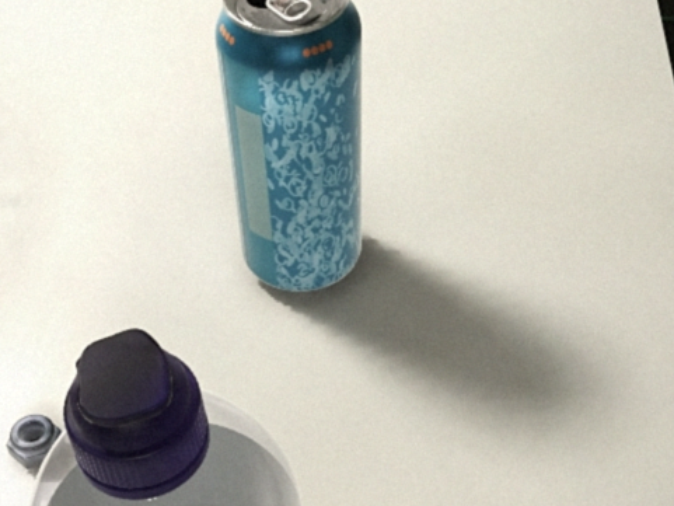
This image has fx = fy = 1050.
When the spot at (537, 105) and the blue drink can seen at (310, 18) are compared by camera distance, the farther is the spot at (537, 105).
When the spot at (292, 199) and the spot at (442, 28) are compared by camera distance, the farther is the spot at (442, 28).
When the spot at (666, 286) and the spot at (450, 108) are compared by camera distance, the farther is the spot at (450, 108).
